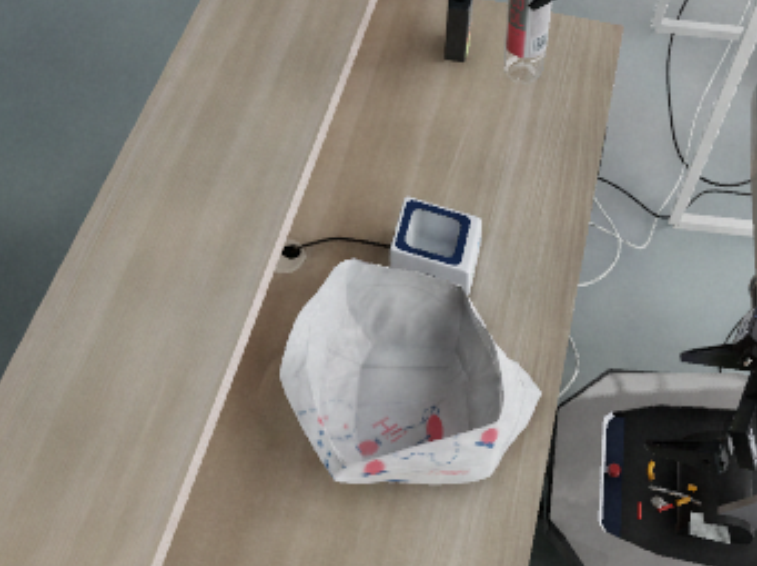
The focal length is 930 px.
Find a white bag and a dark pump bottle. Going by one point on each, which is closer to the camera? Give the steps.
White bag: at (347, 360), depth ≈ 117.5 cm
Dark pump bottle: at (456, 52), depth ≈ 144.9 cm
Comparison: 117.5 < 144.9
Closer to the camera: white bag
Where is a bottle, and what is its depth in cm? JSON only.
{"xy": [520, 47], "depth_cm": 125.8}
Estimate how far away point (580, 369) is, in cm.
207.6
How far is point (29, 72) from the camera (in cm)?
242.2
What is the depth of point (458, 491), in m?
1.111
